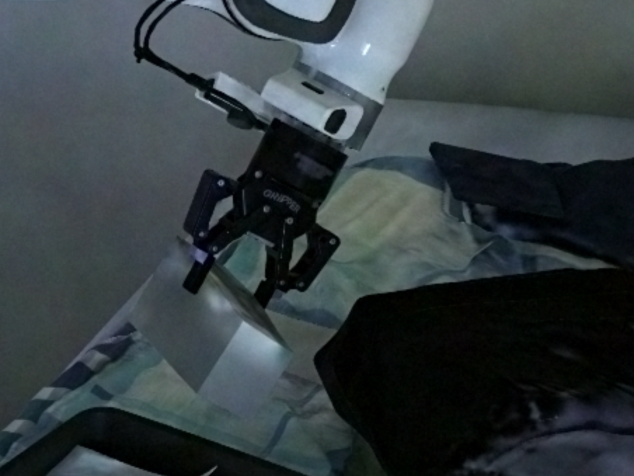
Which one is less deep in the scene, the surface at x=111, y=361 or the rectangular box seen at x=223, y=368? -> The rectangular box seen at x=223, y=368.
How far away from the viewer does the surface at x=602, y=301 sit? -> 2.63 m.
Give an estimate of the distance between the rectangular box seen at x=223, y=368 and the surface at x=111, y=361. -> 0.40 m.
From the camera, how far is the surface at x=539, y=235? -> 2.93 m.
